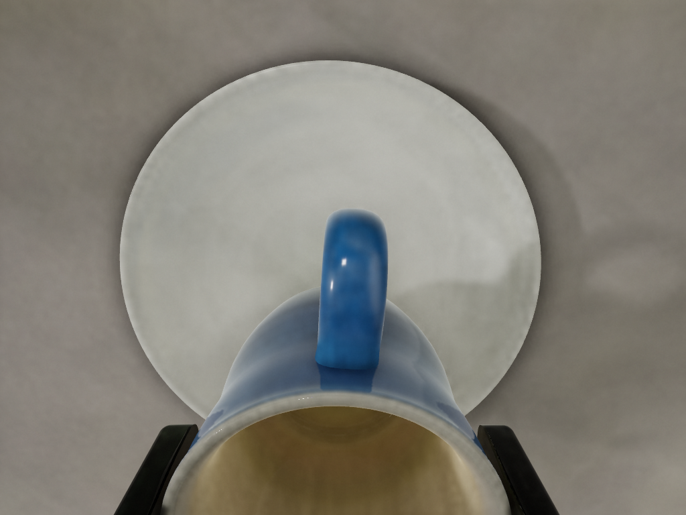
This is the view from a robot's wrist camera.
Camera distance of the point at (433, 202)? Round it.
0.16 metres

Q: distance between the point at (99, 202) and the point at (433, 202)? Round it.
0.12 metres

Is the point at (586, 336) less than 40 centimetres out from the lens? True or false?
true

